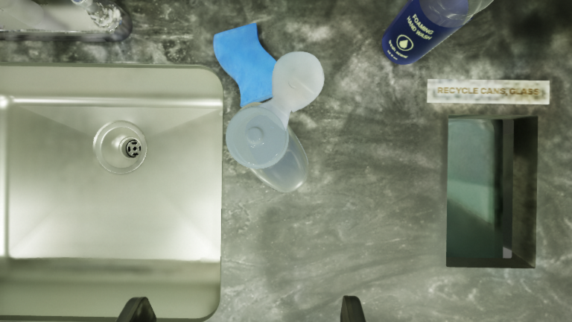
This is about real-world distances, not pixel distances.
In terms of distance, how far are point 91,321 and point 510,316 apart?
2.095 feet

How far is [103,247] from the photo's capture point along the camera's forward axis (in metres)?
0.493

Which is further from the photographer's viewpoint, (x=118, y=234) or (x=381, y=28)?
(x=118, y=234)

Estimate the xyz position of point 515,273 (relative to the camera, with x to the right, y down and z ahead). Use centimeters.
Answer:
(34.9, 17.0, 34.8)

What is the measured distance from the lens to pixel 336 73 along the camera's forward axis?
34.9cm

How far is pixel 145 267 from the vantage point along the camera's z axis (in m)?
0.488

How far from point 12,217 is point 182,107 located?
1.431 ft

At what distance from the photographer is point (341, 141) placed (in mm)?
349

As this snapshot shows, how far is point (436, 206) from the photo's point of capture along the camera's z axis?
1.143 feet

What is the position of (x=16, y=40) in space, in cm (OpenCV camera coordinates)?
(-41.2, -18.4, 35.0)

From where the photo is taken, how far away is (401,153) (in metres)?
0.348

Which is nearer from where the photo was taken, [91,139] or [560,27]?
[560,27]

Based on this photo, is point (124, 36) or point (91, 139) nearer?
point (124, 36)

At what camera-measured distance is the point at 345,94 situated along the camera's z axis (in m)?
0.349

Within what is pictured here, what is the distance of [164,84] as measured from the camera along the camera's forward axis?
0.440m

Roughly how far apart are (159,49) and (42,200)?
1.463ft

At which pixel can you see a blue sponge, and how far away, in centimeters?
(252, 61), 32.9 centimeters

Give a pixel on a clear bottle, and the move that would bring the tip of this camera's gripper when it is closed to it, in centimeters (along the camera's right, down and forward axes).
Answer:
[250, 141], offset (0.1, -6.9, -0.7)

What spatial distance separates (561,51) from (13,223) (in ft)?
3.472
